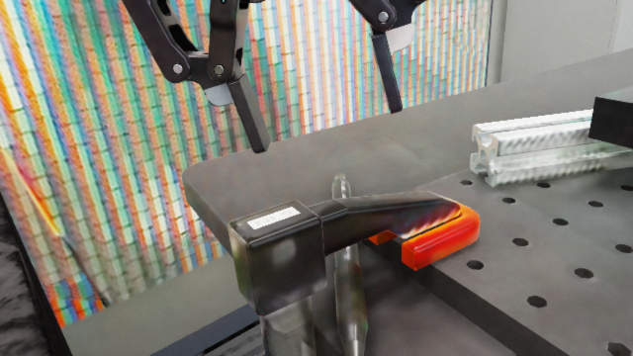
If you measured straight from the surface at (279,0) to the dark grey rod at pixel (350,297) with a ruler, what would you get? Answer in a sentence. In the real scene, the surface at (279,0) and the dark grey rod at pixel (350,297) are separated by 1074 millimetres, point to point.
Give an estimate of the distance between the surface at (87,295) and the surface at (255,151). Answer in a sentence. The surface at (87,295) and the surface at (255,151) are 963 millimetres apart.
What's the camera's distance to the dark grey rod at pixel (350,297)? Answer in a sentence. The estimated depth of the dark grey rod at pixel (350,297) from the camera is 158 millimetres.
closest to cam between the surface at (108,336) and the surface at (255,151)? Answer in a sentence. Checking the surface at (108,336) against the surface at (255,151), the one with less depth is the surface at (255,151).
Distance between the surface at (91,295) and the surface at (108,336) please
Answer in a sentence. Measured in 3D, the distance from the surface at (91,295) to the surface at (108,336) is 125 millimetres.
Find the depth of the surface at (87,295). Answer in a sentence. The camera is separated from the surface at (87,295) by 1014 millimetres.
